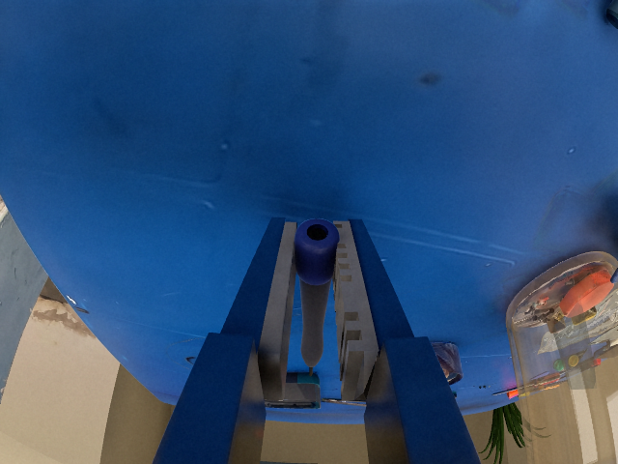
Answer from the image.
Measured in 3D, the distance from point 453,228 to point 470,264 is 2.6 centimetres.
Seen from the camera, point 277,287 lies at a depth of 5.1 centimetres.
Point 470,264 has a depth from the camera of 11.0 centimetres.
Relative to the camera, point 502,139 sits at a depth of 6.8 centimetres.
Along the camera's viewing axis, point 365,110 is 6.5 centimetres out.
The depth of point 563,234 is 9.5 centimetres.
The distance between the lens and point 453,228 is 9.4 centimetres.
